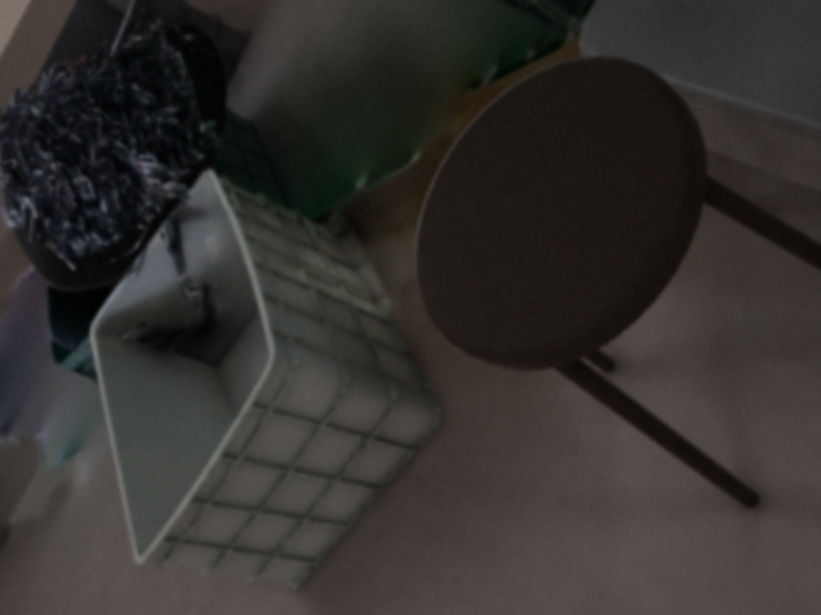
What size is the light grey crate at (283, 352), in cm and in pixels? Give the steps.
Physical span ≈ 61.3 cm
Edge pixels: (126, 523), (353, 261)
Span in the image = √((353 - 126)² + (523 - 261)²) = 347 px
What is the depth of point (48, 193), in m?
1.657
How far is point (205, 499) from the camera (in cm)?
127.7
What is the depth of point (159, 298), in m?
1.768
